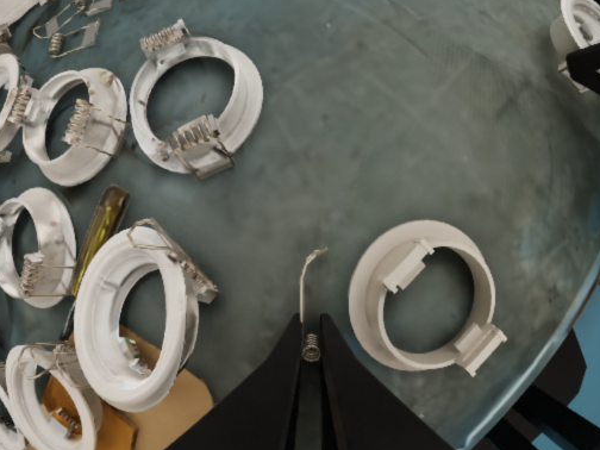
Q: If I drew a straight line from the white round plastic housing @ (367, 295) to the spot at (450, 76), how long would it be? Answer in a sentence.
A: The straight-line distance between the white round plastic housing @ (367, 295) and the spot at (450, 76) is 102 mm.
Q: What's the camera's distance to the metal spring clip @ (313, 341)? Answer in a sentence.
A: Measured from the camera, the metal spring clip @ (313, 341) is 103 mm away.
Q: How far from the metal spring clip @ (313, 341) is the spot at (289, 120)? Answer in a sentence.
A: Going straight from the spot at (289, 120) to the metal spring clip @ (313, 341) covers 83 mm.
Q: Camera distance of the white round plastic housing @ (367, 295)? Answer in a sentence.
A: The camera sees the white round plastic housing @ (367, 295) at a depth of 112 mm.
